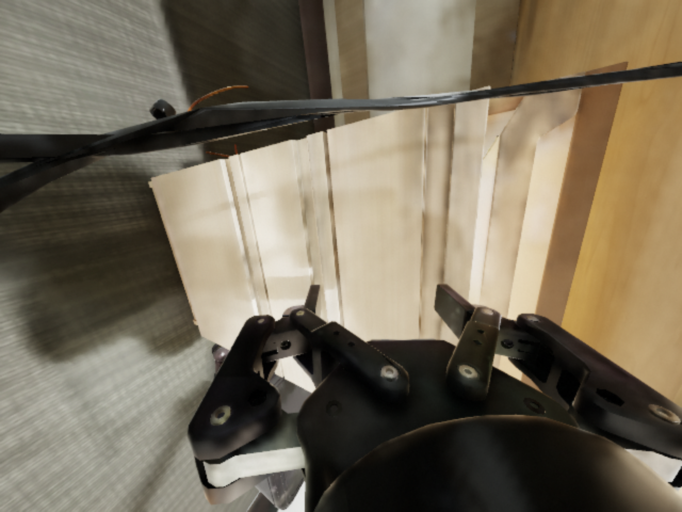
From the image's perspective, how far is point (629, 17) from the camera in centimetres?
14.1

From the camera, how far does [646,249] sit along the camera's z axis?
0.371 feet

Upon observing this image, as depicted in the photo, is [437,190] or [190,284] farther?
[190,284]

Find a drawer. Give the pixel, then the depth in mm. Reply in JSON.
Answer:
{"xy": [220, 283], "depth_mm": 411}

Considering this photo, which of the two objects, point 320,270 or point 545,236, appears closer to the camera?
point 545,236

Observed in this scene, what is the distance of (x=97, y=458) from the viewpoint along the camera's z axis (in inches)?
17.79

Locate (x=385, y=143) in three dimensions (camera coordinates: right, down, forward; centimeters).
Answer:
(4.0, -10.1, 18.6)

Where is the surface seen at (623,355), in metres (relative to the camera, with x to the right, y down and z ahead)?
(0.166, 0.058, 0.122)

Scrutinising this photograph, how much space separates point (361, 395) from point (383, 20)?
3.668 ft

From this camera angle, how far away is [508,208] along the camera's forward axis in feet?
0.518

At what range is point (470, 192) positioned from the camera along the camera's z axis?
0.542 ft

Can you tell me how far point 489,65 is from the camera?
0.604 meters

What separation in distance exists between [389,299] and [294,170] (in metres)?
0.184

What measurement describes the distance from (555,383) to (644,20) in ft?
0.733

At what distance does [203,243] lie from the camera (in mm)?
401

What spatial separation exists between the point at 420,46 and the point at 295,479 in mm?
1532

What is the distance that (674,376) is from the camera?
0.093 meters

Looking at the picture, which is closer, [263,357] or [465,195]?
[263,357]
